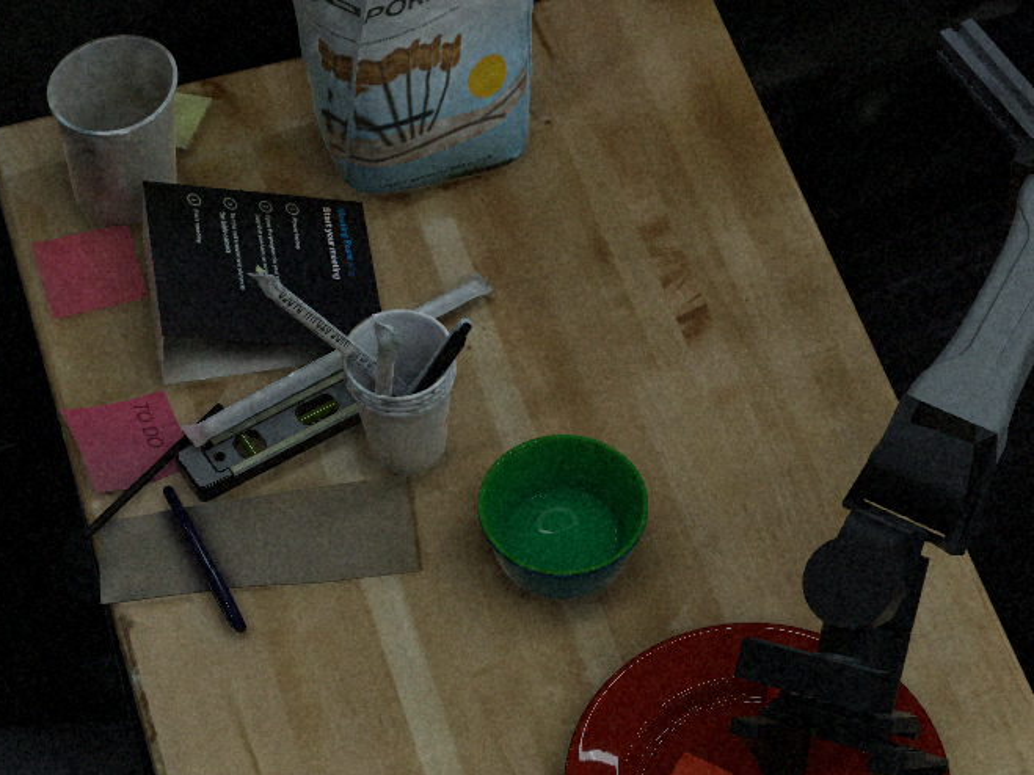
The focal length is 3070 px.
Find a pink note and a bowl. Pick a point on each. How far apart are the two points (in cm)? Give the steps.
Pink note: at (66, 269), depth ≈ 234.5 cm
Bowl: at (557, 538), depth ≈ 217.8 cm
Difference in the image plane ≈ 42.4 cm
Depth difference = 234.5 - 217.8 = 16.7 cm
Total distance = sqrt(difference in the image plane^2 + depth difference^2) = sqrt(42.4^2 + 16.7^2) = 45.6 cm
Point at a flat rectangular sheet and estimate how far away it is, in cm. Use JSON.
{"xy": [355, 546], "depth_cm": 219.7}
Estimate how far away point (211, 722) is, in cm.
212.4
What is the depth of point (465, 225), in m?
2.358
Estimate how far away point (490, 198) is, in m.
2.371
